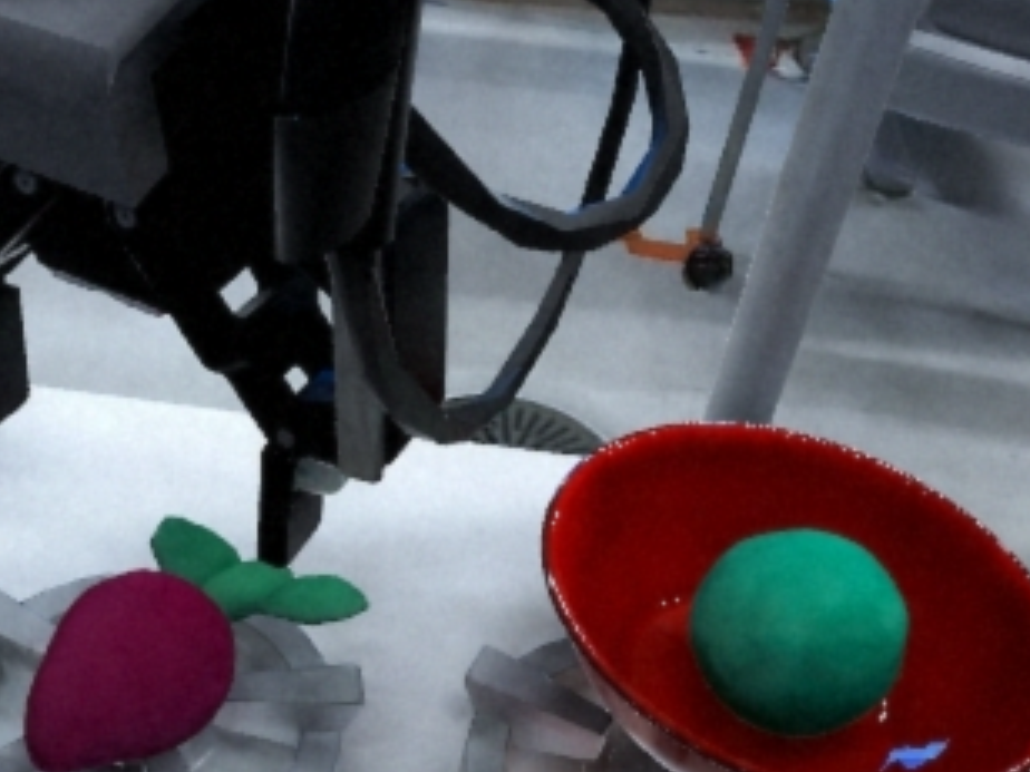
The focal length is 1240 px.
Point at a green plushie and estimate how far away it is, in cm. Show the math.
Pixel: (837, 653)
Opposite edges: (686, 633), (908, 633)
Span in the image = 908 − 686 = 222 px
Physical span ≈ 6.4 cm
Depth = focal length × physical span / span in the image = 1240 × 6.4 / 222 = 35.7 cm
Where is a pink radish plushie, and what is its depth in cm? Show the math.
Pixel: (115, 696)
Opposite edges: (117, 571), (220, 709)
Span in the image = √((220 − 117)² + (709 − 571)²) = 172 px
Physical span ≈ 5.2 cm
Depth = focal length × physical span / span in the image = 1240 × 5.2 / 172 = 37.5 cm
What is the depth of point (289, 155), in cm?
12.5
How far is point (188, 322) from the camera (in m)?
0.258
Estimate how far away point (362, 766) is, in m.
0.401
